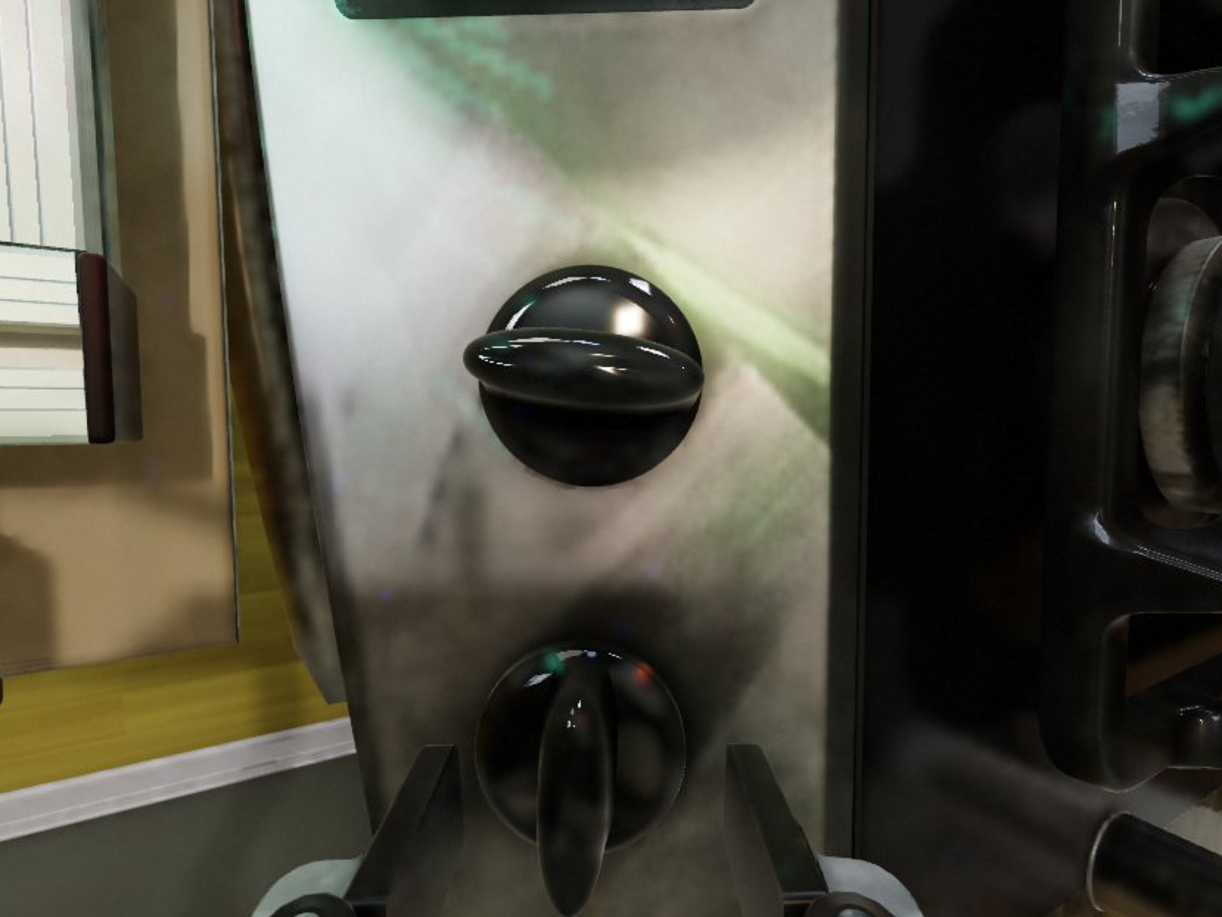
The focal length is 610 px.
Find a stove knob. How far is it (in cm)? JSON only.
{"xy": [543, 366], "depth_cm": 10.2}
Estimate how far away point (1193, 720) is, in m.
0.172
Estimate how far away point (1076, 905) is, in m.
0.209
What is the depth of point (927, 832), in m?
0.161
